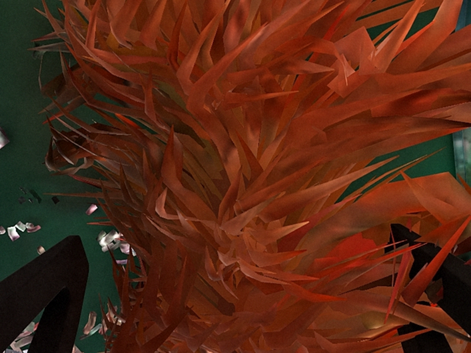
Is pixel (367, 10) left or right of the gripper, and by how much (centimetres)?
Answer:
4.4 cm right
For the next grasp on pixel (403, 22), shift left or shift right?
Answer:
right
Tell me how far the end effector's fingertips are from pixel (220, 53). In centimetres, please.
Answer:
5.5 cm
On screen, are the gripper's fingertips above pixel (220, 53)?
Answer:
no
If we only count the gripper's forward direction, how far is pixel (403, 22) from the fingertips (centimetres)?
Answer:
1.0 cm
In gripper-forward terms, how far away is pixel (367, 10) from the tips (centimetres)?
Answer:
4.8 cm
